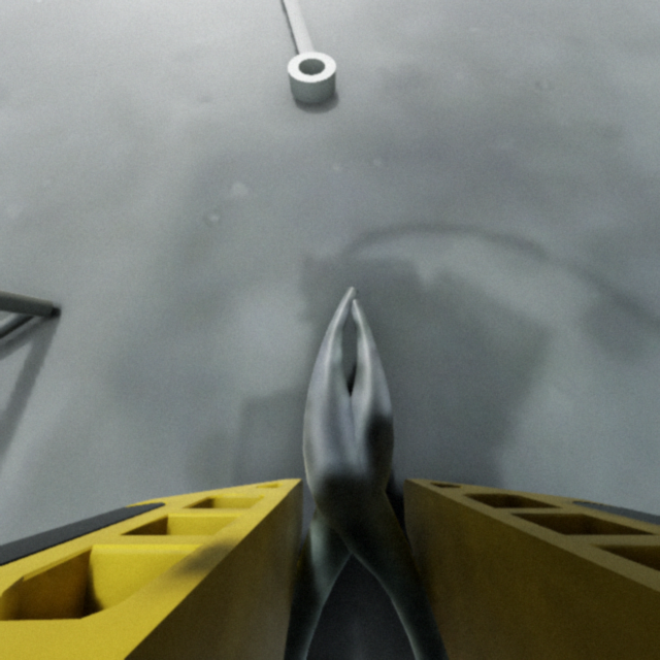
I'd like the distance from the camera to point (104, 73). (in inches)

6.1 inches

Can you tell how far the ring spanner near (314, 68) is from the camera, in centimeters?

14.3 centimeters

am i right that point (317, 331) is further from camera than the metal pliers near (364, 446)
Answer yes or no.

yes

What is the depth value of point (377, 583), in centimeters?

7.4 centimeters

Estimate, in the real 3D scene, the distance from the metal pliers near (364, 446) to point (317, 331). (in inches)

2.2 inches

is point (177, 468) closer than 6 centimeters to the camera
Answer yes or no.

no

